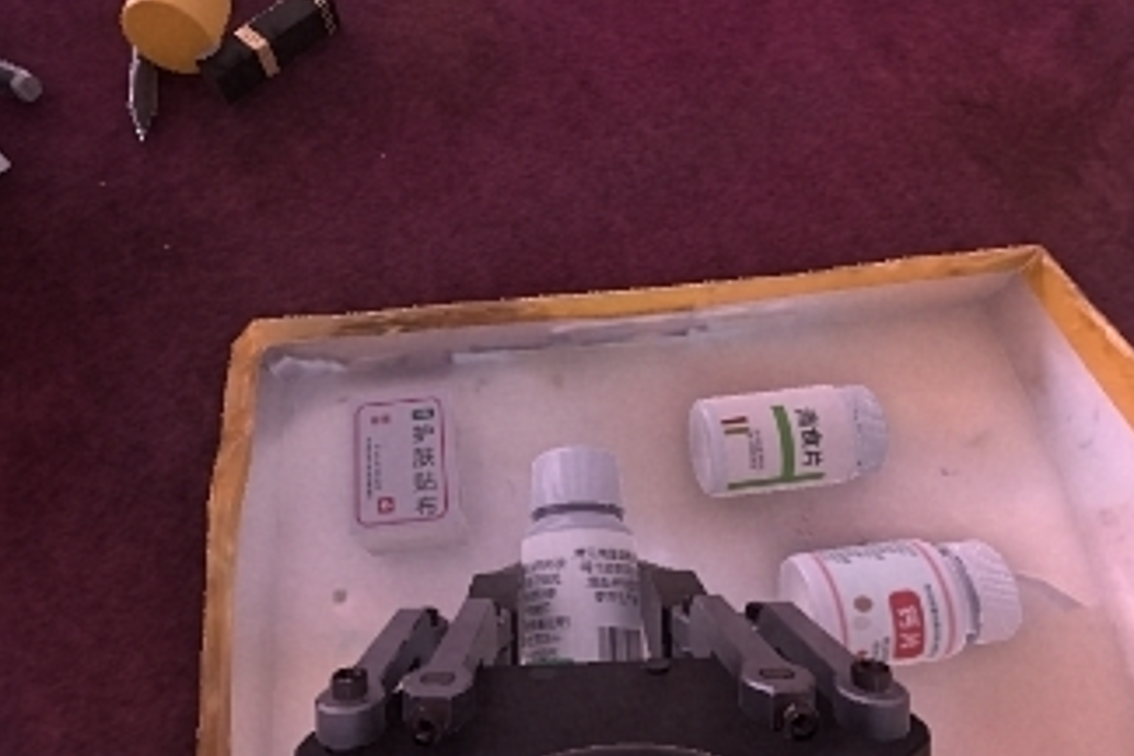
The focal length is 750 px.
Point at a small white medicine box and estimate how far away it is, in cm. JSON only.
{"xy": [418, 512], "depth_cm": 23.4}
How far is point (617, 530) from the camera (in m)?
0.208
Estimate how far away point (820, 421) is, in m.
0.245
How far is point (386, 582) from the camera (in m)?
0.259
